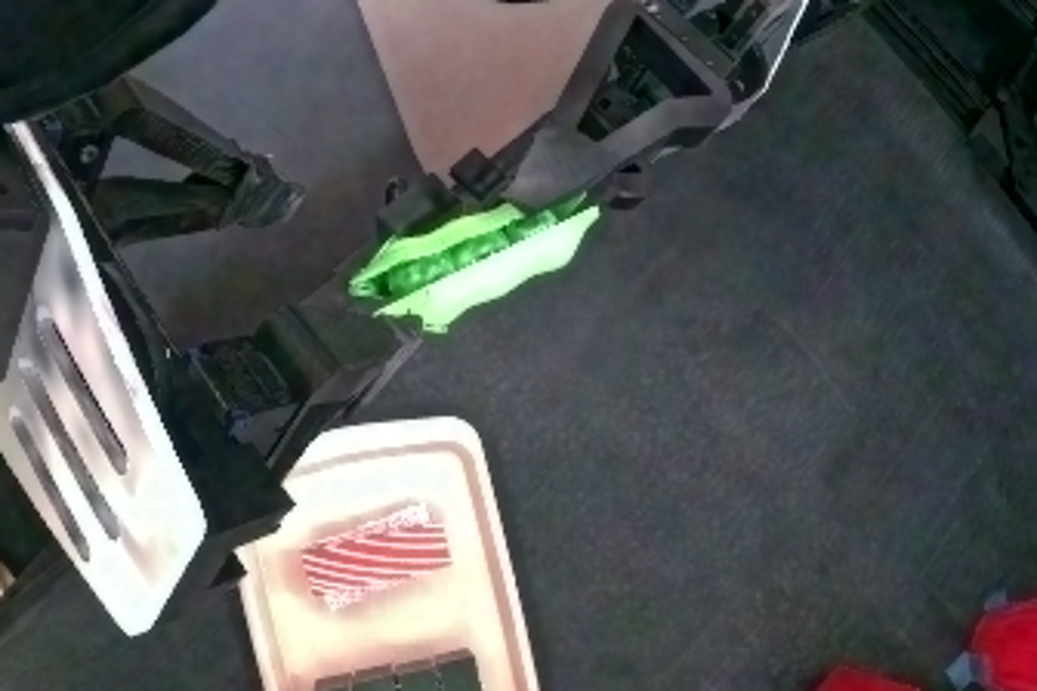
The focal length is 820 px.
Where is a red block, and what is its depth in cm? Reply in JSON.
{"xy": [387, 559], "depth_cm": 42.1}
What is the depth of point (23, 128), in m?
0.142
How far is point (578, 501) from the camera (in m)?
0.478
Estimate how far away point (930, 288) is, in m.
0.538
